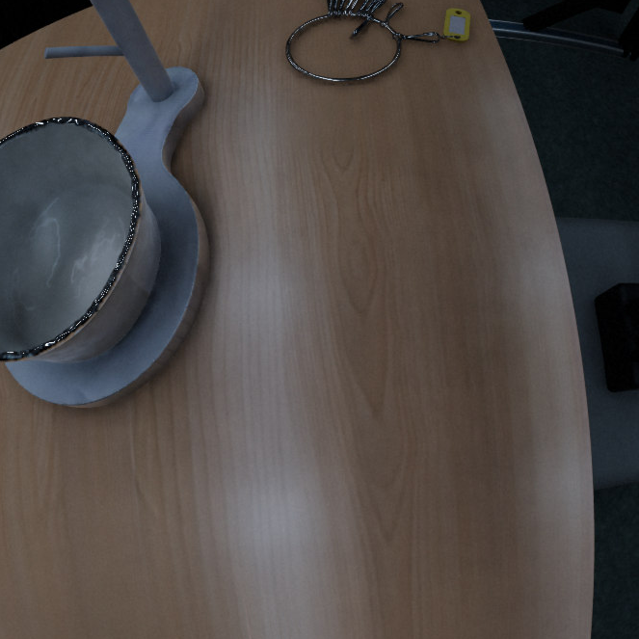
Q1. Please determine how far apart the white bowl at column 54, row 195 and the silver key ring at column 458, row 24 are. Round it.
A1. 33 centimeters

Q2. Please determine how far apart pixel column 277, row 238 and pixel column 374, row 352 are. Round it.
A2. 9 centimeters

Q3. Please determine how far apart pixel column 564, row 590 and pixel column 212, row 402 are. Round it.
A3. 24 centimeters

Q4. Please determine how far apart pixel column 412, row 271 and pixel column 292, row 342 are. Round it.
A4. 8 centimeters

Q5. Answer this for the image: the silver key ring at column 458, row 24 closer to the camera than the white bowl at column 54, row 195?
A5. no

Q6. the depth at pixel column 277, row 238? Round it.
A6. 27 centimeters

